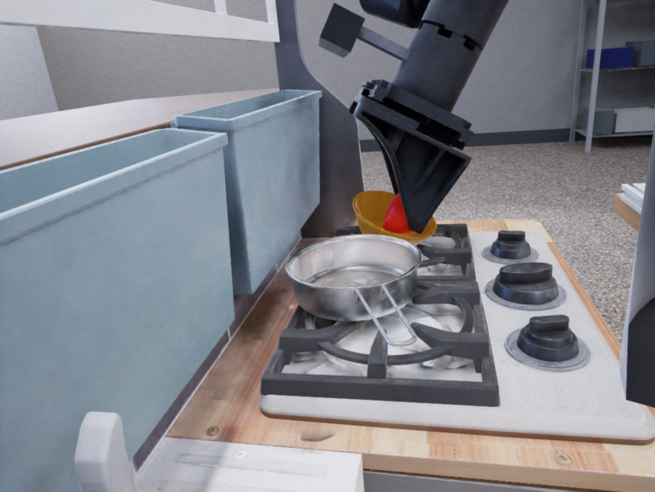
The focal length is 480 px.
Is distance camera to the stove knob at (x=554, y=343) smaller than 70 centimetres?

Yes.

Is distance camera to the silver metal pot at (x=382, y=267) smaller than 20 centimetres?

No.

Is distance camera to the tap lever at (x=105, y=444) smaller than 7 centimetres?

No.

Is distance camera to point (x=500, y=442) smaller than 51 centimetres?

Yes.

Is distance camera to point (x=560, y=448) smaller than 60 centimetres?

Yes.

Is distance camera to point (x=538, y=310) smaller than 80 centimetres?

Yes.

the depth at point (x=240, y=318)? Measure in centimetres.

39.3

